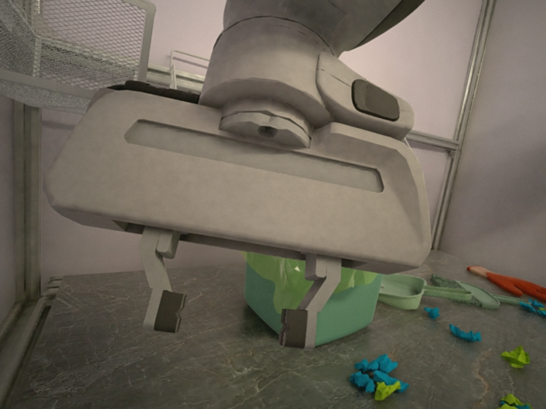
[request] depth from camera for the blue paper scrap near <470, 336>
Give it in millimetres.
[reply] 442
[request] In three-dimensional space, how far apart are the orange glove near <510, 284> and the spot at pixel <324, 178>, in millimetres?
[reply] 818
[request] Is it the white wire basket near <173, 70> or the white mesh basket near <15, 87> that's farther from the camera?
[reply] white wire basket
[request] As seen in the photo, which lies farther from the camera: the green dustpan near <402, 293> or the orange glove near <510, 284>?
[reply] orange glove
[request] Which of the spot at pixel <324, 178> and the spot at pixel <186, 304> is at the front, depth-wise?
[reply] spot at pixel <324, 178>
